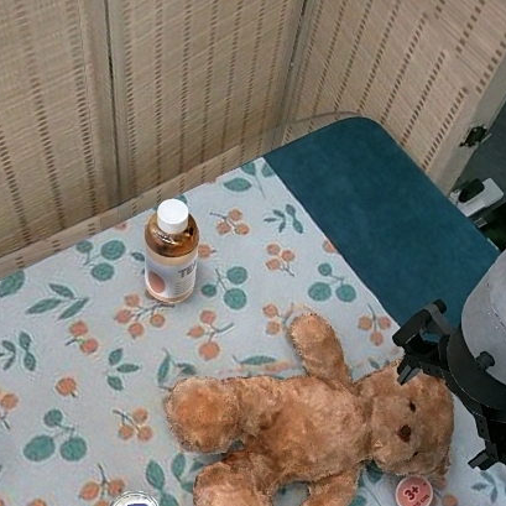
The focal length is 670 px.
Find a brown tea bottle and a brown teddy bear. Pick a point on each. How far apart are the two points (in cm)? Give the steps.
Brown tea bottle: at (177, 276), depth ≈ 87.1 cm
Brown teddy bear: at (280, 422), depth ≈ 80.0 cm
Gap across the image ≈ 22.1 cm
Depth gap = 87.1 − 80.0 = 7.1 cm
Total distance = √(gap across the image² + depth gap²) = √(22.1² + 7.1²) = 23.2 cm
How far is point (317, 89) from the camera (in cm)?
136.8
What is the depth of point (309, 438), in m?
0.786
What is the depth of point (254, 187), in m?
1.062
